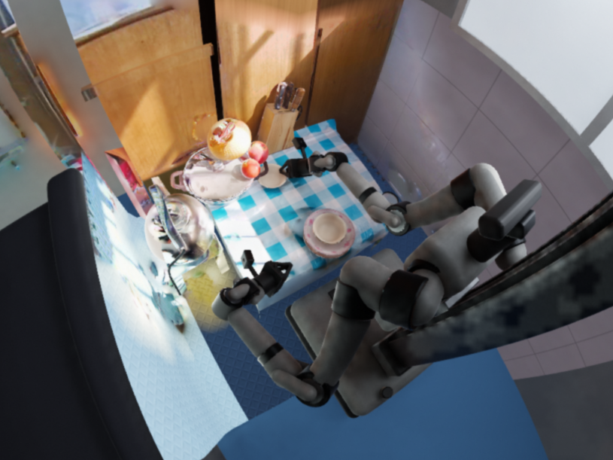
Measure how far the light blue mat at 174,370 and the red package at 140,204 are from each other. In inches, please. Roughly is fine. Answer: 28 inches
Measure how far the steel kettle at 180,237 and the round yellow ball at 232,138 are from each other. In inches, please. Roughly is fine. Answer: 14 inches
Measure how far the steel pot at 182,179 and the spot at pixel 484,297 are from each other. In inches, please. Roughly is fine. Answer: 39 inches
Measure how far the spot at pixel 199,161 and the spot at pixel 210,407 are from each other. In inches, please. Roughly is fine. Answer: 35 inches
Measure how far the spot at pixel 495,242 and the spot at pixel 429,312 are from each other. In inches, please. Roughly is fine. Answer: 6 inches
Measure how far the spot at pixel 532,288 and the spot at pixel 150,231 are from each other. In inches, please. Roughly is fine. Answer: 39 inches
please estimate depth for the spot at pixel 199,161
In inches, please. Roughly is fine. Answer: 41 inches
